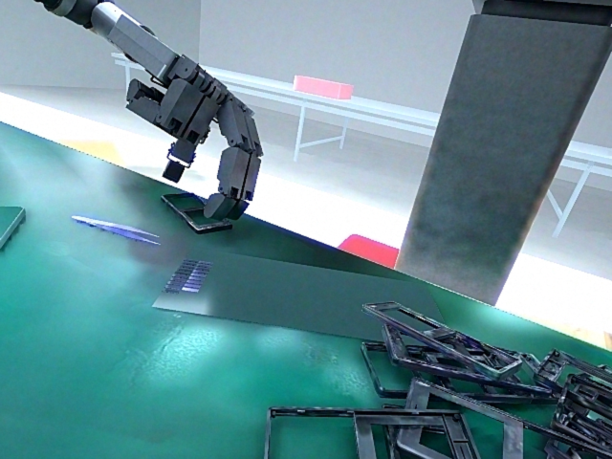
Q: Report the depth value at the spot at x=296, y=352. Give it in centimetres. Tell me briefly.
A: The depth is 29.6 cm.
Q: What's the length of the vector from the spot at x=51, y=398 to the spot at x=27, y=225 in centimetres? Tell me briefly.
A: approx 26.4 cm
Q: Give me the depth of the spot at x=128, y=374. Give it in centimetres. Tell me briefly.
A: It's roughly 25.0 cm from the lens.
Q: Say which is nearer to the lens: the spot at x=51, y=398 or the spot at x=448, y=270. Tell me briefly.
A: Should be the spot at x=51, y=398.
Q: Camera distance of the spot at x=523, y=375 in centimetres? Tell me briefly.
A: Looks like 31.6 cm.
